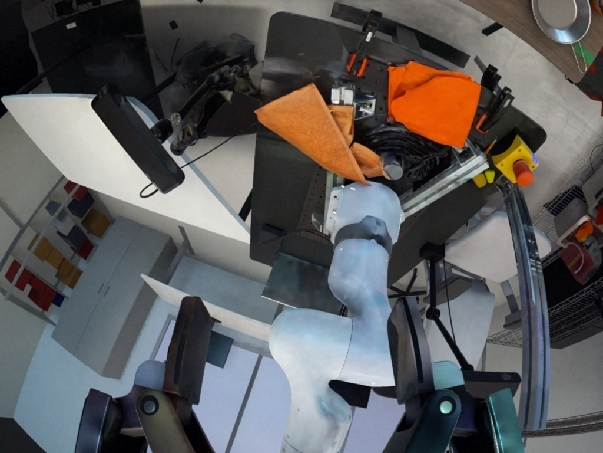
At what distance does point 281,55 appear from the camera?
44.8 centimetres

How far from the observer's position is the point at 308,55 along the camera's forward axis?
435 millimetres

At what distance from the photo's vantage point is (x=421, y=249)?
77.9cm

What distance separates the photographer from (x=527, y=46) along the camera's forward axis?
2.266 ft

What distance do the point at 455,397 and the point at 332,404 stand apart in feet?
1.296

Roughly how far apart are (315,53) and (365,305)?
0.453 meters

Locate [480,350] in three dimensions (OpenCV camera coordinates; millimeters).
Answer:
(913, 628, 1079)

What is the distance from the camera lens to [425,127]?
449mm

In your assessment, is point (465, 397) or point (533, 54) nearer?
point (465, 397)

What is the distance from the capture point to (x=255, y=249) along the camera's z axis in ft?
3.646

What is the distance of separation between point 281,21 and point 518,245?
2.011 ft

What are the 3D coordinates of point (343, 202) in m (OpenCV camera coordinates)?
(0.089, -0.052, 0.569)

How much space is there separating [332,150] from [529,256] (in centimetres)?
43.3

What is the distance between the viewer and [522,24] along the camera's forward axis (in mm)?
274

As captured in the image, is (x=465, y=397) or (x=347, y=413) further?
(x=347, y=413)

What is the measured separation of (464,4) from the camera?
685 mm
